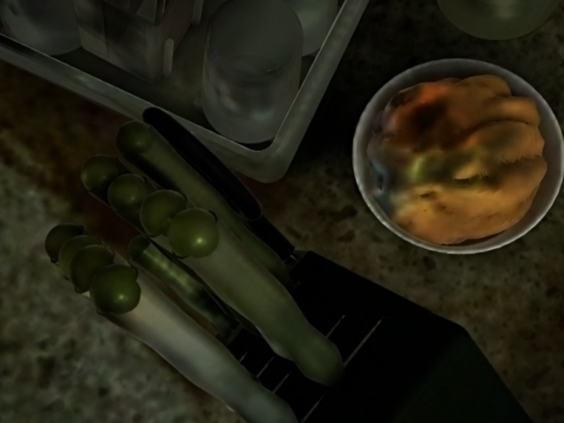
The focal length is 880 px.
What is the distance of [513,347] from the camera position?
2.003 ft

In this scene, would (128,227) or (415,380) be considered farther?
(128,227)

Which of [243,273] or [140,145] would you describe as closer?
[243,273]

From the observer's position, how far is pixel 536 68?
2.208 ft

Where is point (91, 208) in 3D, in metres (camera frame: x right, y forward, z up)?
(-0.147, 0.678, 0.002)

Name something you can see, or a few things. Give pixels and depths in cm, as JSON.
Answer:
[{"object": "kitchen knife", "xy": [257, 286], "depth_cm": 34.3}, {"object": "orange food", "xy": [486, 171], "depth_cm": 56.7}]

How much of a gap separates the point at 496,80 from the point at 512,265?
0.133 metres

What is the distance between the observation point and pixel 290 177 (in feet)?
2.191

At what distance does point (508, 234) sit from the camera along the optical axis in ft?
1.890

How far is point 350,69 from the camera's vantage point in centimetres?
69.0

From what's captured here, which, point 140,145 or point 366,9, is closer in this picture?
point 140,145

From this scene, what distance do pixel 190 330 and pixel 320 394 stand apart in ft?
0.318

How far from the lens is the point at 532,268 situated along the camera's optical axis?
0.626 m

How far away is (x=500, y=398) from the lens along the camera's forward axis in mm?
422

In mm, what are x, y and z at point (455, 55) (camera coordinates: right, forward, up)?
(135, 684, 121)

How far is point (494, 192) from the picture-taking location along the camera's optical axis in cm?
55.9

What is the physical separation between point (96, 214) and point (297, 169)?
158 millimetres

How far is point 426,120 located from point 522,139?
0.062 m
